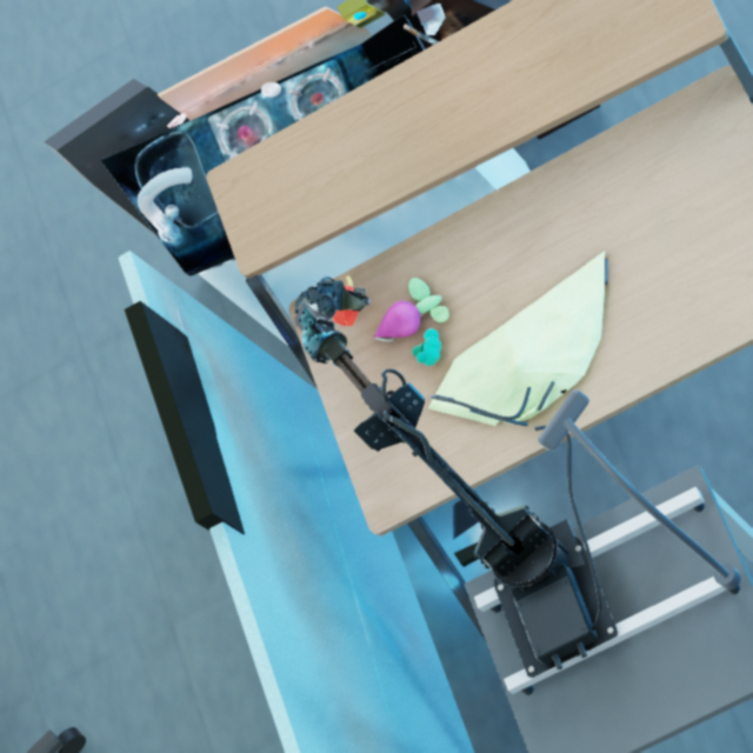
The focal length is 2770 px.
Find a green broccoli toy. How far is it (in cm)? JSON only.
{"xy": [424, 352], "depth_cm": 425.8}
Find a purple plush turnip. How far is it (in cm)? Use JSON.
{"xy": [402, 322], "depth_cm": 428.0}
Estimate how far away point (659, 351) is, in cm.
413.0
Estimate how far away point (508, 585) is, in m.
4.083
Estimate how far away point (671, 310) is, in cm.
414.5
